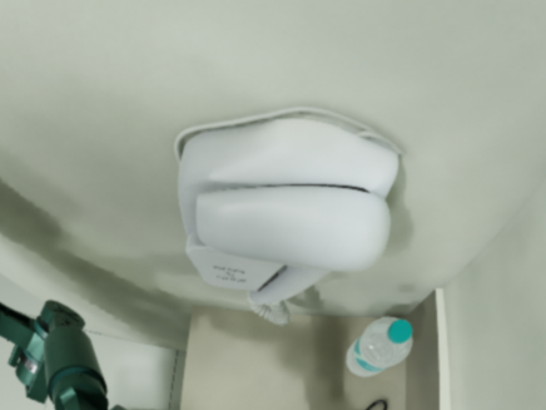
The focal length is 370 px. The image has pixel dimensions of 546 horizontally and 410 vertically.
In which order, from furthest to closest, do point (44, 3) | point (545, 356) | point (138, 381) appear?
point (138, 381)
point (545, 356)
point (44, 3)

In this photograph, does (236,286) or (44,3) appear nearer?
(44,3)

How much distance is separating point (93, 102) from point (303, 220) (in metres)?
0.194

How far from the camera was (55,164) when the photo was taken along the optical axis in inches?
13.98

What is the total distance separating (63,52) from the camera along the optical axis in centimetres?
22.7

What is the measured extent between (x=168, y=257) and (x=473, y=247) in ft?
1.412

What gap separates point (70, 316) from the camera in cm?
43.2

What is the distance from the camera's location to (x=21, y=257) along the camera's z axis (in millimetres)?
673

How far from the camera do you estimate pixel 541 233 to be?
29.8 centimetres

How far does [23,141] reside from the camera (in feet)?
1.062

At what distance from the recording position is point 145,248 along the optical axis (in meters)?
0.519

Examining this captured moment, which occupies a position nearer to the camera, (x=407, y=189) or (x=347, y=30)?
(x=347, y=30)

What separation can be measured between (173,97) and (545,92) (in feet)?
0.920

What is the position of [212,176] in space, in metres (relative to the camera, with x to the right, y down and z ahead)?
(-0.045, -0.021, 0.271)

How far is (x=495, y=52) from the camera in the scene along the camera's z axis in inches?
7.63

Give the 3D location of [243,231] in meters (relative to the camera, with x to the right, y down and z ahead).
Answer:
(-0.021, 0.019, 0.265)

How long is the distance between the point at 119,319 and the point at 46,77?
3.144 ft
